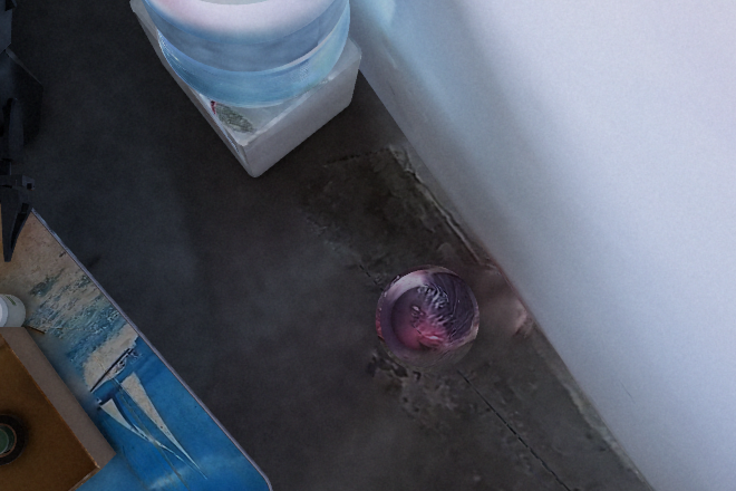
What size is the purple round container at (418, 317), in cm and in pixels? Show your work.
Physical size ~ 18.0 cm
Edges: (390, 355), (465, 281)
Size in pixels = sqrt((465 - 390)**2 + (355 - 281)**2) = 105 px
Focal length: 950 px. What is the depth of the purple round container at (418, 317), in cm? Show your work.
Distance = focal length * physical size / size in pixels = 950 * 18.0 / 105 = 162.9 cm
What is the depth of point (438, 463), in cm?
165.9
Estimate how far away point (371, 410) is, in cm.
166.8
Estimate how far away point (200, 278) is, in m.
1.688
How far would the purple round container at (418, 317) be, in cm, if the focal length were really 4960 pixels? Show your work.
Distance = focal length * physical size / size in pixels = 4960 * 18.0 / 105 = 850.3 cm
